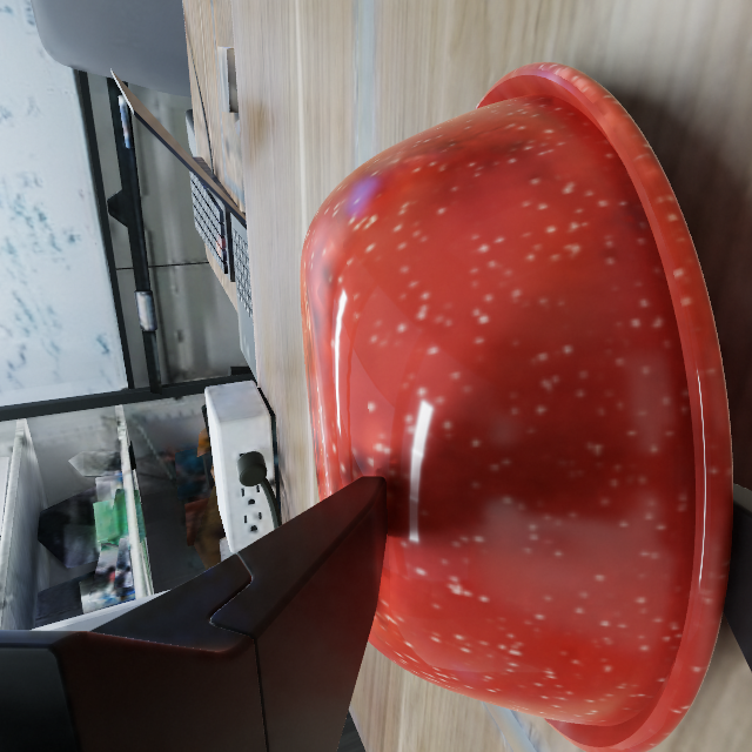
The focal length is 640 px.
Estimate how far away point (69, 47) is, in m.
1.386
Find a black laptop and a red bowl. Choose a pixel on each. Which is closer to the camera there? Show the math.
Black laptop: at (244, 279), depth ≈ 84.3 cm
Red bowl: at (593, 593), depth ≈ 10.2 cm
Depths: 10.2 < 84.3
Answer: red bowl
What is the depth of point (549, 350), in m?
0.098
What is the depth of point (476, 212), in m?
0.108
